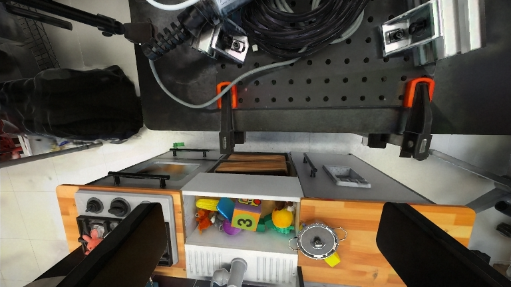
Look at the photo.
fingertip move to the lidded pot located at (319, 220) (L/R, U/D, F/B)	0.154 m right; 0.265 m down; 0.295 m forward
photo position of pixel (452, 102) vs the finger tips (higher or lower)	higher
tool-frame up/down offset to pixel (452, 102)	0.031 m up
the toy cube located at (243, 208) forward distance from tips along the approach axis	0.342 m
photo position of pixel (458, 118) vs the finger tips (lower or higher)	higher
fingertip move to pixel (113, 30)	0.211 m left; 0.130 m up; 0.221 m forward
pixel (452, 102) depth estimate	0.255 m
